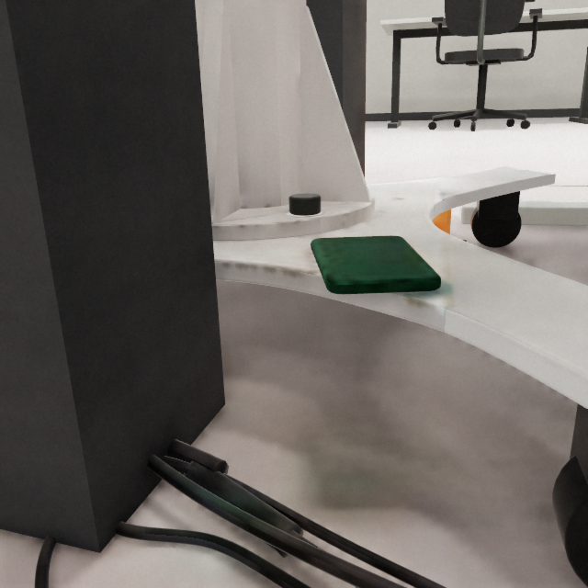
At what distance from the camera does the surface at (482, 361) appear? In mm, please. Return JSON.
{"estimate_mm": 442}
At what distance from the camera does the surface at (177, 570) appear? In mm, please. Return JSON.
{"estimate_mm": 251}
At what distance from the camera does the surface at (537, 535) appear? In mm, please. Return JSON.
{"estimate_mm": 265}
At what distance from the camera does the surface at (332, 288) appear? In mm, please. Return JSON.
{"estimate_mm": 292}
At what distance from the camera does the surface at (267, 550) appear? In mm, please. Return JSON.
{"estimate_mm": 260}
